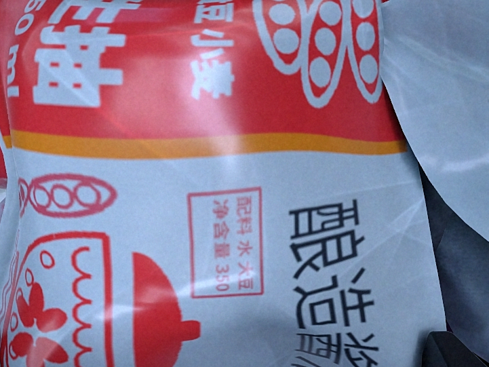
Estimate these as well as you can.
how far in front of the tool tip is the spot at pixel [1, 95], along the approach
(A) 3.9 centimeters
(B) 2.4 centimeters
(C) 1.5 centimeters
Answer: (A)
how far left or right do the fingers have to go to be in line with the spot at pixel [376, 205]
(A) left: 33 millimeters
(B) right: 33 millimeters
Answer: (B)
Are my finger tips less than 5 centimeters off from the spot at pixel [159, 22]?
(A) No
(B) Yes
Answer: (A)
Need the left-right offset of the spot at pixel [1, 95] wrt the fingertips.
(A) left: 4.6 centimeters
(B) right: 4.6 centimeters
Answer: (A)
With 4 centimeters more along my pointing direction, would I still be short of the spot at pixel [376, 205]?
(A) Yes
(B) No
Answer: (B)
